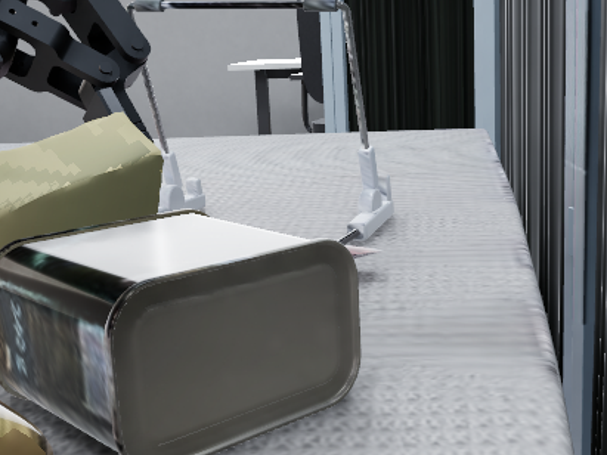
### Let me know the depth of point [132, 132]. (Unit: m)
0.327

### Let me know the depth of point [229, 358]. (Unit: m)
0.265

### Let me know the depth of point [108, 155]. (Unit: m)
0.317

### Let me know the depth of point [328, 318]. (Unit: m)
0.288

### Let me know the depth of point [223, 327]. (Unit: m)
0.262

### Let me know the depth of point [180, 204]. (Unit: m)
0.617

